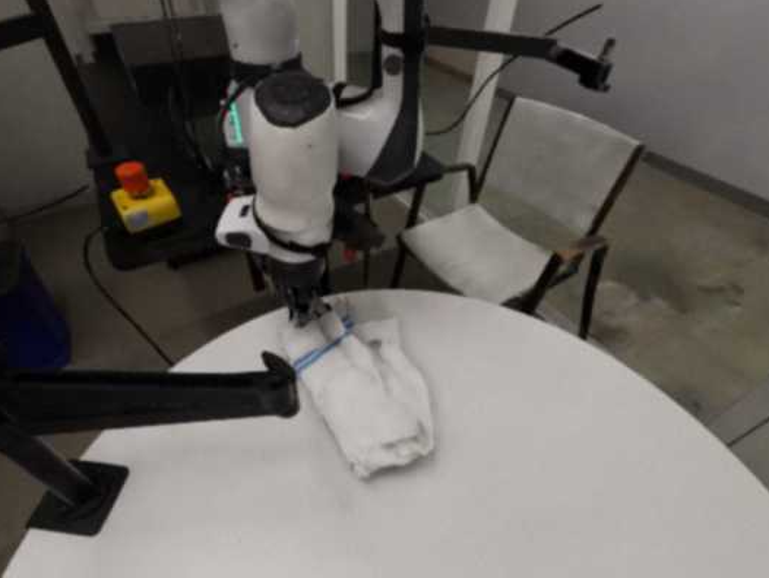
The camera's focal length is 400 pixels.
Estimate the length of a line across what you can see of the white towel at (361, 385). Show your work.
Actual size ≈ 14.9 cm
Endpoints: (317, 408), (410, 361)
Size in the image = √((410 − 317)² + (408 − 361)²) = 104 px
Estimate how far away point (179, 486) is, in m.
0.49
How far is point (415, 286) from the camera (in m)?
1.77
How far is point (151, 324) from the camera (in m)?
1.58
